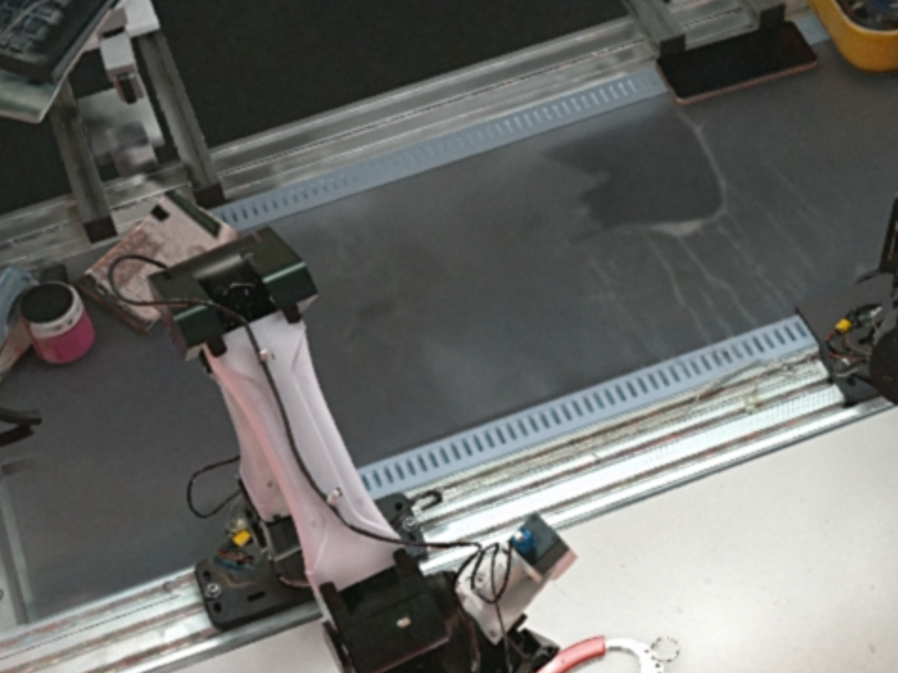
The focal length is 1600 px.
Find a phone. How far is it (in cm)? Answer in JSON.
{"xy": [721, 74], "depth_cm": 171.7}
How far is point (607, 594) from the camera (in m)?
1.383
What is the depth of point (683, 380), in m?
1.506
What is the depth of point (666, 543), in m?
1.407
